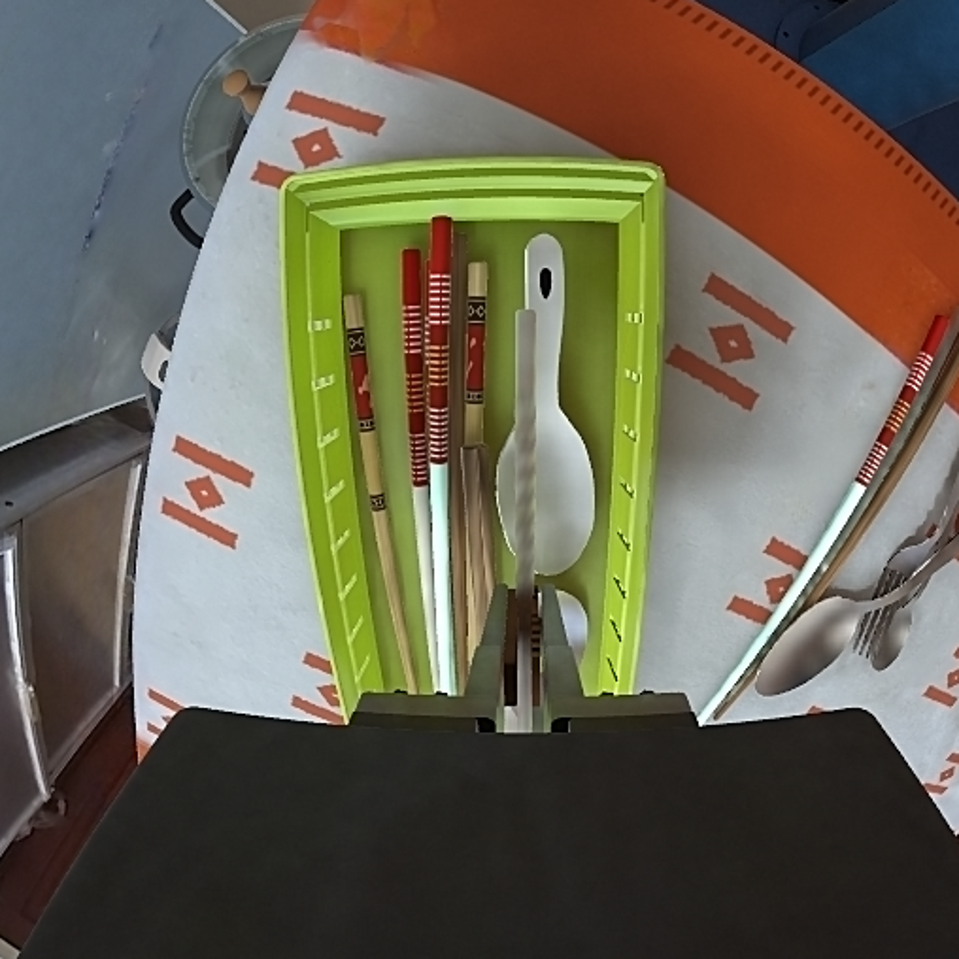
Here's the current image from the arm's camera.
[INFO] EE-frame delta to the tan decorated chopstick at (376,501): 5.8 centimeters to the left, 1.5 centimeters up, 5.3 centimeters forward
[INFO] fingertip move to the brown wooden chopstick at (457,380): 2.4 centimeters to the left, 6.1 centimeters up, 5.3 centimeters forward
[INFO] lateral correction for the large steel spoon at (827,616): Right
[INFO] the large steel spoon at (827,616) z-depth: 24.6 centimeters
[INFO] wrist frame vert delta from the tool axis to the large steel spoon at (827,616): 5.0 centimeters down
